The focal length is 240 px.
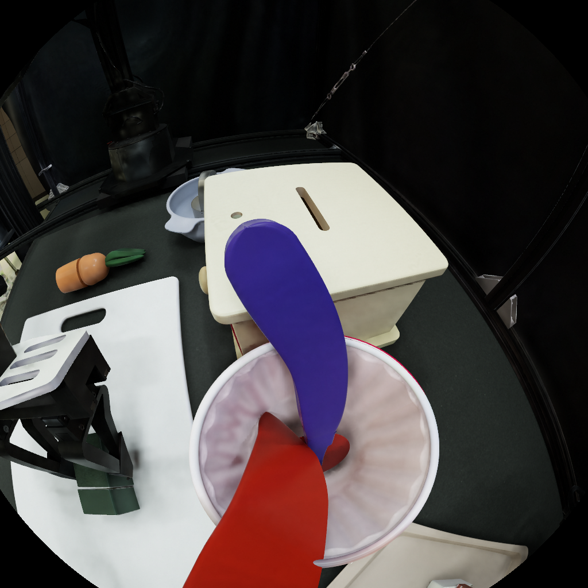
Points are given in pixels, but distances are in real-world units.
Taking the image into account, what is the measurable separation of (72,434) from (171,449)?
0.329ft

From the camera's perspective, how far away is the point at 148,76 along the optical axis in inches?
13.45

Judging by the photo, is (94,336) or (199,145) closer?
(94,336)

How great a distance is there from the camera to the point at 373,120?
359 millimetres

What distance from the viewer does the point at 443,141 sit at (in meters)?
0.24

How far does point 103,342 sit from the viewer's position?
0.20 m

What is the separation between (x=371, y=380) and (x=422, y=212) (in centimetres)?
33.4

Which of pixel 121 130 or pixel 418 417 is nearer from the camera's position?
pixel 418 417

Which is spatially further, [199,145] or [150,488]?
[199,145]

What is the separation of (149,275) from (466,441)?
390mm

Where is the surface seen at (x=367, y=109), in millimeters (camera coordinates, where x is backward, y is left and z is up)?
(-360, -141, 356)

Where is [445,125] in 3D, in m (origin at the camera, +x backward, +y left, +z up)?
(-0.227, -0.204, 0.227)

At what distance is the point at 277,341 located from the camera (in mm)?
83

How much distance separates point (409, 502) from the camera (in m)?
0.06

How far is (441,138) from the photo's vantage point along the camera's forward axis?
0.24m

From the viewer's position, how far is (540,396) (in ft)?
0.52

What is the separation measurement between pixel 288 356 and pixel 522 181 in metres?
0.30
